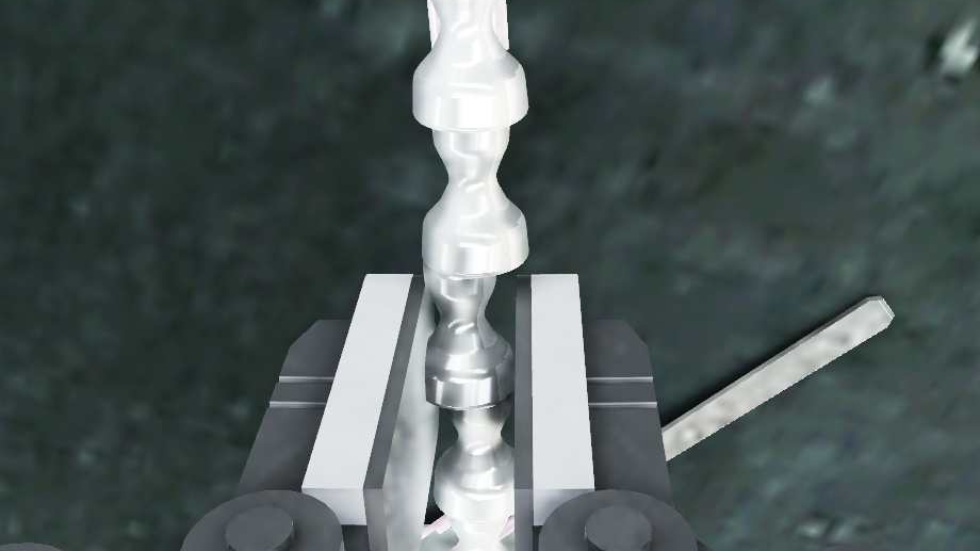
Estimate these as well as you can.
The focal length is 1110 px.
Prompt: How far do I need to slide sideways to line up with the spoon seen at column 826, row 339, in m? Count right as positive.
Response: +0.054

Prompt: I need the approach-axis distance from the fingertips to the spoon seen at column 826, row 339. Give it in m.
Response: 0.052

